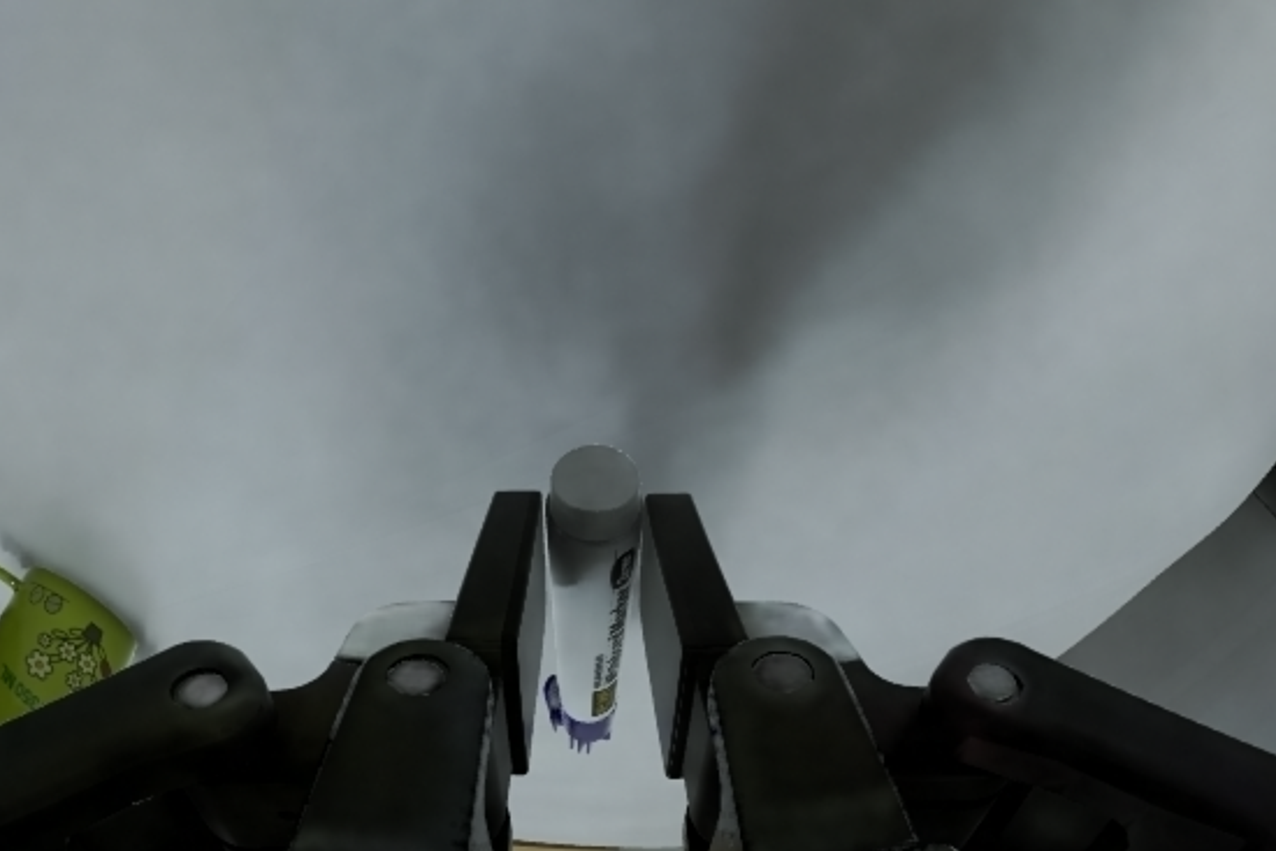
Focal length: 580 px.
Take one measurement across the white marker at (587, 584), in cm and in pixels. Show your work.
True size ~ 1.4 cm
Opposite edges: (550, 584), (633, 584)
Size in pixels = 633 - 550 = 83 px
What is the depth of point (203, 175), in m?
0.104
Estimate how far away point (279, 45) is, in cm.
8.9
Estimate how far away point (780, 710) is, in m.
0.038
